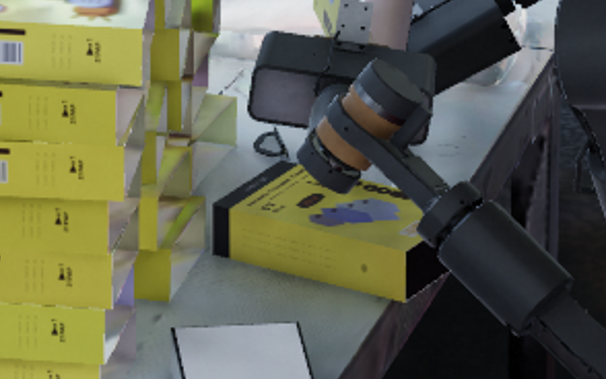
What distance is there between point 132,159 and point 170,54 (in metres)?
0.27

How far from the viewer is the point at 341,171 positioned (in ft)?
12.92

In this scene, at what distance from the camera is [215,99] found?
4433mm

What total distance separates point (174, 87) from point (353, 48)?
0.605ft

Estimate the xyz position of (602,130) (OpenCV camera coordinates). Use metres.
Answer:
(0.211, -0.041, 3.665)

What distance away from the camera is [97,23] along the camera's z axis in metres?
3.86

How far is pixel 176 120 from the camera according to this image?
4.25 m

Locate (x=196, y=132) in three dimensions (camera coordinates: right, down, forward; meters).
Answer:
(-0.089, -0.048, 4.364)

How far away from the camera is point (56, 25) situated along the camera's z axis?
12.667 ft

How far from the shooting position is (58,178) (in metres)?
3.89

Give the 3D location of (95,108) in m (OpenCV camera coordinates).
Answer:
(-0.154, -0.061, 3.868)

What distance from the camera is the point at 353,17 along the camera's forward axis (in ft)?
13.58

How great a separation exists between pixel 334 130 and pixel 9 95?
9.81 inches

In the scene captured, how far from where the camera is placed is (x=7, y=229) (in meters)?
3.92

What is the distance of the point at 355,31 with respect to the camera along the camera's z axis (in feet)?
13.58
